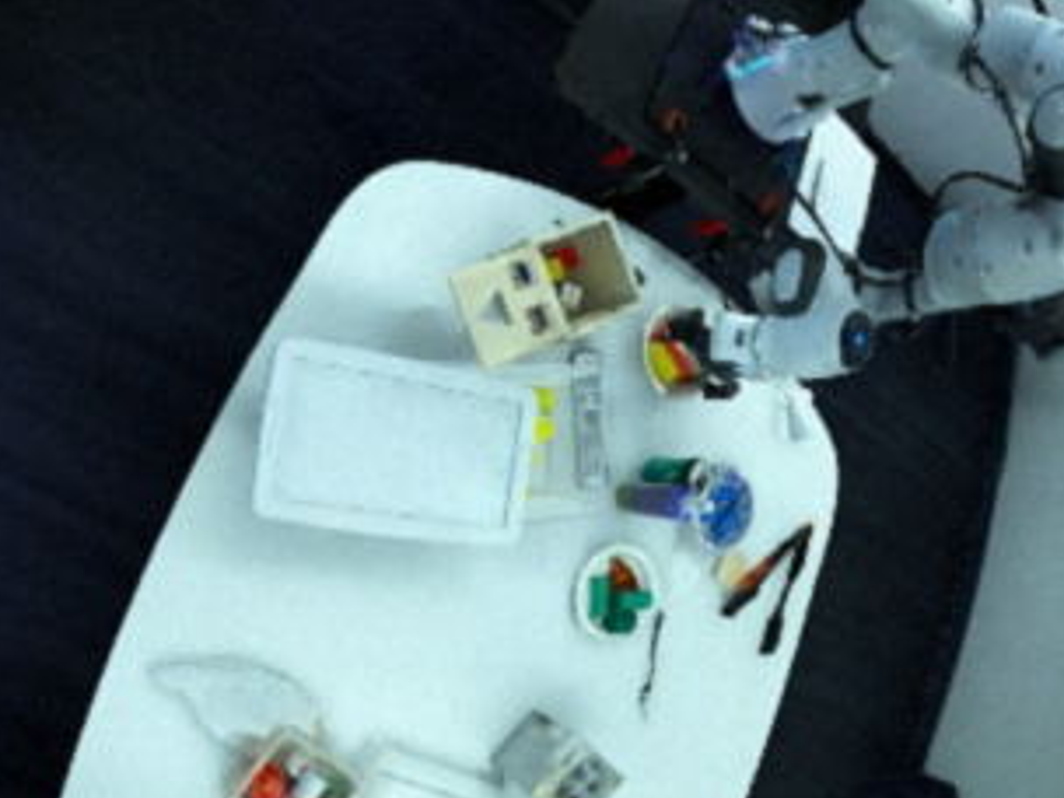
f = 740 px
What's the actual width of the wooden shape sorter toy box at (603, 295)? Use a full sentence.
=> The wooden shape sorter toy box at (603, 295) is approximately 141 millimetres in width.
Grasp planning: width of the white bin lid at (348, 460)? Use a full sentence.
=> The white bin lid at (348, 460) has a width of 201 millimetres.
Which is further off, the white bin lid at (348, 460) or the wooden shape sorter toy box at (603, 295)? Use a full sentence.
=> Of the white bin lid at (348, 460) and the wooden shape sorter toy box at (603, 295), the one farther from the camera is the wooden shape sorter toy box.
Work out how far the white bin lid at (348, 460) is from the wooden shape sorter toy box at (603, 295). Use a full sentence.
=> Measured point to point, the white bin lid at (348, 460) and the wooden shape sorter toy box at (603, 295) are 444 millimetres apart.
